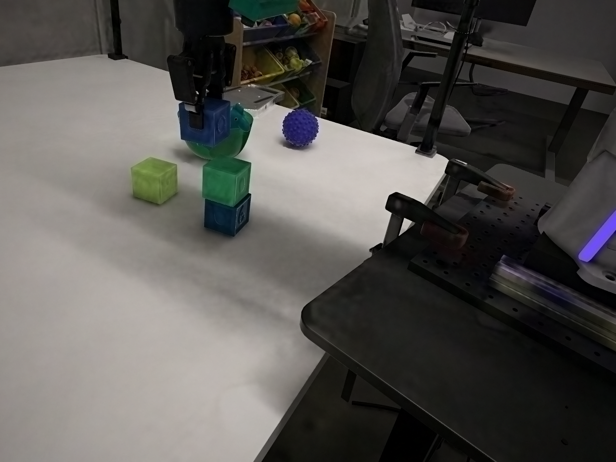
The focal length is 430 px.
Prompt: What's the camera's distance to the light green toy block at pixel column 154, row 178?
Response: Around 692 millimetres.

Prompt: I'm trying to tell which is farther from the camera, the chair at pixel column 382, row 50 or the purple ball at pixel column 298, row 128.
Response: The chair.

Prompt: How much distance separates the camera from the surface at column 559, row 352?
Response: Around 401 millimetres.

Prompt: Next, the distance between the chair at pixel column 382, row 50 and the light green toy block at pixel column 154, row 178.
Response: Around 1553 millimetres.

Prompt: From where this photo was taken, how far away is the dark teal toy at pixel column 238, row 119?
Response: Around 809 millimetres.

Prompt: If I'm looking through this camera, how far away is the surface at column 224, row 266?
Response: Around 604 millimetres.

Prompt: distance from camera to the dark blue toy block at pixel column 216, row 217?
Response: Around 659 millimetres.

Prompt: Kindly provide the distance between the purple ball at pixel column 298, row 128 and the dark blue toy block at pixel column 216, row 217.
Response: Around 386 millimetres.

